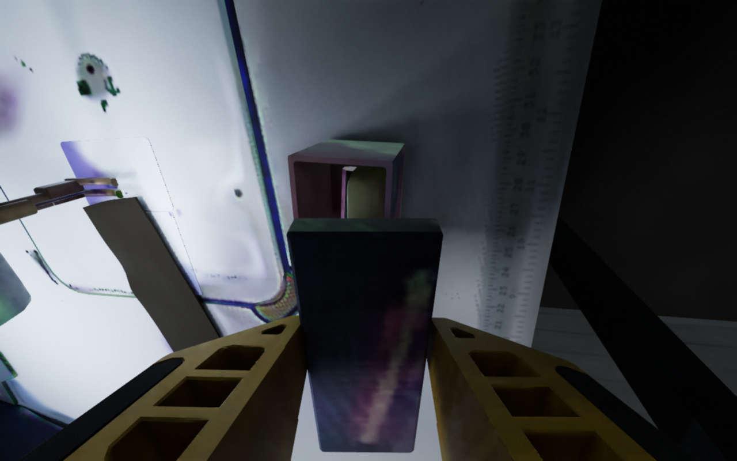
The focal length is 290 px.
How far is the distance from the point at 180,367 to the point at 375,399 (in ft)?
0.201

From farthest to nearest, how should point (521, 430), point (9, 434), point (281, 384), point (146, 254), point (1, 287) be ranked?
1. point (9, 434)
2. point (146, 254)
3. point (1, 287)
4. point (281, 384)
5. point (521, 430)

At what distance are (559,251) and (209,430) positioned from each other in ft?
1.697

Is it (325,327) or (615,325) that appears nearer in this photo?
(325,327)

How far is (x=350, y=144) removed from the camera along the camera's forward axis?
110 mm

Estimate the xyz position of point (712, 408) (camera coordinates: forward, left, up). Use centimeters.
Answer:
(21.9, -25.7, -13.3)

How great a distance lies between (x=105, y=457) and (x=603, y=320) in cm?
42.5

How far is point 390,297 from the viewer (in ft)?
0.249

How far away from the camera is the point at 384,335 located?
0.083 m

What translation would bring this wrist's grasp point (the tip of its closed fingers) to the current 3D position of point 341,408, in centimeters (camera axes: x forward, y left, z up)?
(0.7, 0.9, -2.9)

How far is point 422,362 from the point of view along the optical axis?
88 millimetres

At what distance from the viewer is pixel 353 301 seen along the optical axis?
0.077m

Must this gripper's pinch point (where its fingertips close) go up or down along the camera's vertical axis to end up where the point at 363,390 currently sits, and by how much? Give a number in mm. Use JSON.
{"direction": "down", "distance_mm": 20}

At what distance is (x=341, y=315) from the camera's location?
0.079m

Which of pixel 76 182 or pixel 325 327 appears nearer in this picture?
pixel 325 327

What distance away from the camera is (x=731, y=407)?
0.719 feet

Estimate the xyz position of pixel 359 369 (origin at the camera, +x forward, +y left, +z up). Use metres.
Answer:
(0.090, 0.003, -0.042)

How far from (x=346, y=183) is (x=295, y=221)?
0.050m

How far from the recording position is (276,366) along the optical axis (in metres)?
0.064

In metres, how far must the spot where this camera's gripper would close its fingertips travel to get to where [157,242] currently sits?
0.140

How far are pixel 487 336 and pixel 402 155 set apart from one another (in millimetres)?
68

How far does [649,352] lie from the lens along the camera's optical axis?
0.876ft

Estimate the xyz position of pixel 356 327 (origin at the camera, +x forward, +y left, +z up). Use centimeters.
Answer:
(8.1, 0.3, -2.7)

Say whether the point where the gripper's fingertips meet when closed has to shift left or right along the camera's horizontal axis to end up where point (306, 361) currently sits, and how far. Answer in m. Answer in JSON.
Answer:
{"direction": "left", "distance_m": 0.018}

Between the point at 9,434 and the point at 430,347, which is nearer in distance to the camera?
the point at 430,347

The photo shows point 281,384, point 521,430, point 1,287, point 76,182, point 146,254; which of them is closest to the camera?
point 521,430
